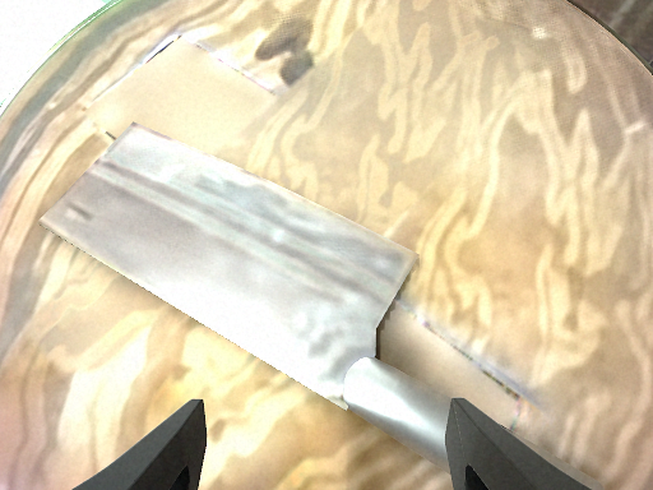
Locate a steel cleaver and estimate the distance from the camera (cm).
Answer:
(151, 185), 27.3 cm

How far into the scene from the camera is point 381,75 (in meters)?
0.303

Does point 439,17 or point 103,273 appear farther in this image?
point 439,17

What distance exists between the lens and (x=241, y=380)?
9.28 inches

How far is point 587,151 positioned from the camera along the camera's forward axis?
280 millimetres

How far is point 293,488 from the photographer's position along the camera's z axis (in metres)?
0.218

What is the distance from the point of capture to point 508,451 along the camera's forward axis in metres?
0.078

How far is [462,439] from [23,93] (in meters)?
0.347

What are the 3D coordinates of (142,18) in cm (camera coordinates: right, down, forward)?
(-13.6, -16.7, 32.5)

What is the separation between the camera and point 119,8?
1.080 ft

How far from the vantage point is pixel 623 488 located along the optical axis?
21.5 cm

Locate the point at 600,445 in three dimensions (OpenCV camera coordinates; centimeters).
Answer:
(13.7, 10.1, 22.2)

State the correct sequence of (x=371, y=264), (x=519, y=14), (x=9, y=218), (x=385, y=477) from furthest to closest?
(x=519, y=14) → (x=9, y=218) → (x=371, y=264) → (x=385, y=477)

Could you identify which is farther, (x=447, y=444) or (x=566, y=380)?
(x=566, y=380)

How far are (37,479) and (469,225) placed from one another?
0.876 ft

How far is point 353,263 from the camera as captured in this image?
251 millimetres

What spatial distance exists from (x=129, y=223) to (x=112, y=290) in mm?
40

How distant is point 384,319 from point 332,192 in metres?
0.084
